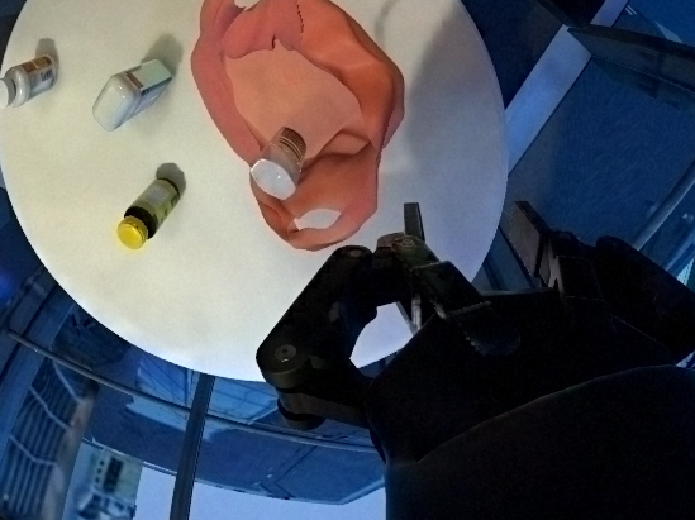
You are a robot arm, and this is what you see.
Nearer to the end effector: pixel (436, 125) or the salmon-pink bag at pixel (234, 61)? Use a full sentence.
Between the salmon-pink bag at pixel (234, 61) and pixel (436, 125), the end effector is closest to pixel (436, 125).
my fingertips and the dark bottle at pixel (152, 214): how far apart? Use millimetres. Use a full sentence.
The separation between the fingertips and the dark bottle at pixel (152, 214) measures 375 mm.
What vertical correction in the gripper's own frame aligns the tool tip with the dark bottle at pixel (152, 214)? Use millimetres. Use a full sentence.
The TCP, moving up or down in gripper coordinates to center on the dark bottle at pixel (152, 214), needs to go 67 mm down.
